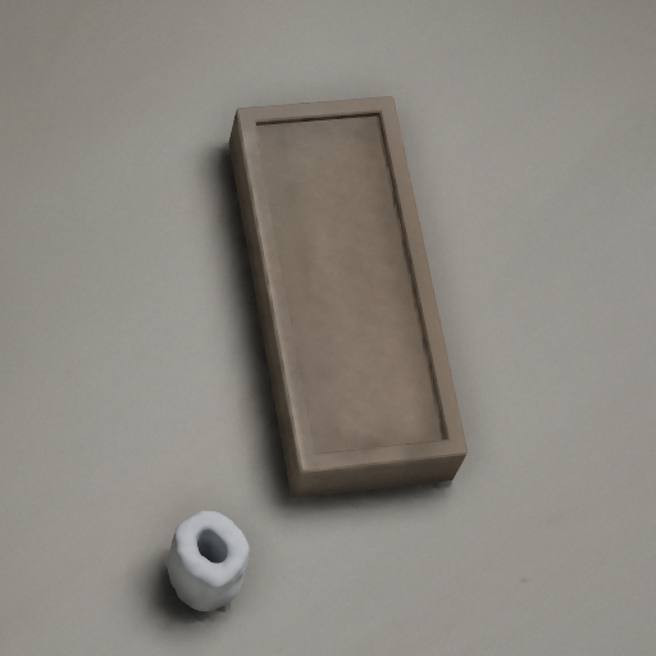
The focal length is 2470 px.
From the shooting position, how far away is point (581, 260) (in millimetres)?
715

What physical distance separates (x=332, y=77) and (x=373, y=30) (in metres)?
0.021

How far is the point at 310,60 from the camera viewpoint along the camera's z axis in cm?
72.9

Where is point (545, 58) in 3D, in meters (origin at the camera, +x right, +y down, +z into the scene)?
(0.065, -0.081, 0.742)

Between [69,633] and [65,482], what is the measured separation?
42mm

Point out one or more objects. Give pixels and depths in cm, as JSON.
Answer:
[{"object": "small white hollow cylinder", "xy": [214, 543], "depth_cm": 64.5}, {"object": "light brown box", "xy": [387, 332], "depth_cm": 67.6}]

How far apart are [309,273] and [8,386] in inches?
3.46

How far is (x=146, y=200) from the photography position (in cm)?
70.2

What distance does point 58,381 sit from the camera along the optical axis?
67.4 centimetres

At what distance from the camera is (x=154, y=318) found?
687 millimetres

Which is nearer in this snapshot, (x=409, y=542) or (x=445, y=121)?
(x=409, y=542)

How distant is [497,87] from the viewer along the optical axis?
73.5 centimetres

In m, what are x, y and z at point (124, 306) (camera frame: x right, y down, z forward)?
(-0.057, -0.006, 0.687)

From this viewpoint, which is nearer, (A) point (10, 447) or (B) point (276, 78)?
(A) point (10, 447)

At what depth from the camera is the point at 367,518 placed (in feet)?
2.202

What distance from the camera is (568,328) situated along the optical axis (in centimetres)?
70.5

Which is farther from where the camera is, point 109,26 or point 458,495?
point 109,26

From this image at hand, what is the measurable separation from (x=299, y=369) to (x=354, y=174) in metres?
0.064
